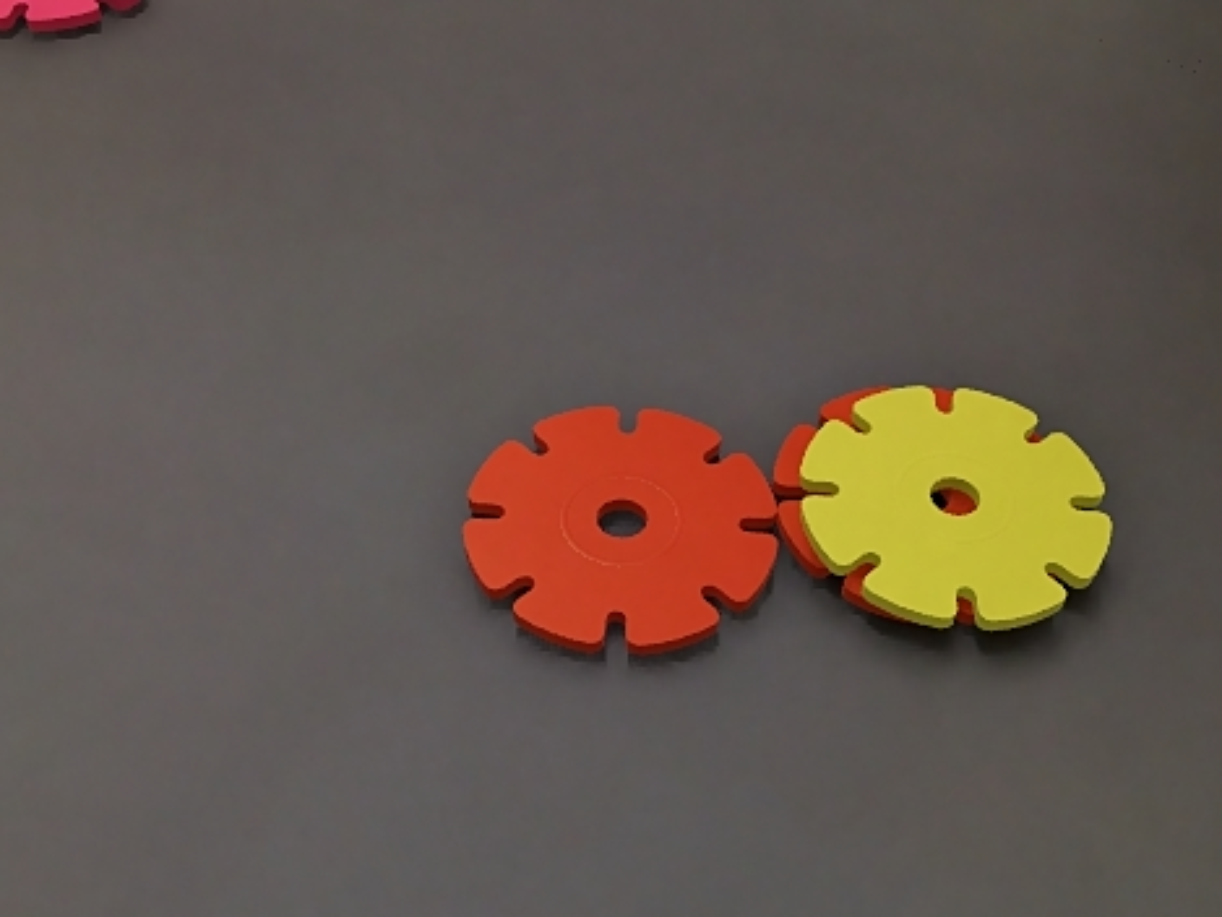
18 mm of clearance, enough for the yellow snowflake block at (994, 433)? No
